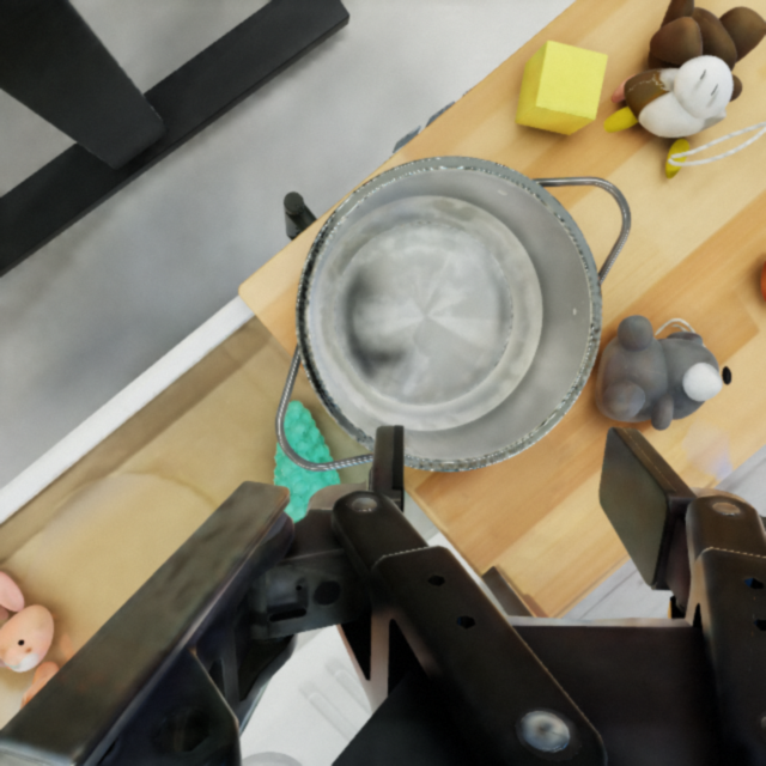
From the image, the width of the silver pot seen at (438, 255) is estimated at 128 mm.
